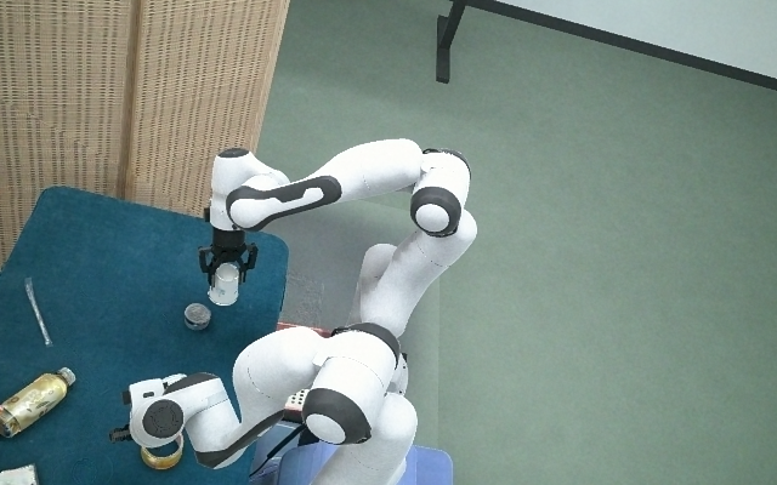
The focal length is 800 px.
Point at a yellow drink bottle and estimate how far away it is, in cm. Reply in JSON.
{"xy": [32, 410], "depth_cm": 175.7}
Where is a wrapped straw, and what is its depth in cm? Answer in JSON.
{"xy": [30, 291], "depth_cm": 200.4}
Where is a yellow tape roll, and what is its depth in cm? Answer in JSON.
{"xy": [169, 460], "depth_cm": 177.5}
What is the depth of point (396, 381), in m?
2.037
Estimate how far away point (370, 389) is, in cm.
124.2
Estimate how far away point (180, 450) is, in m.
1.788
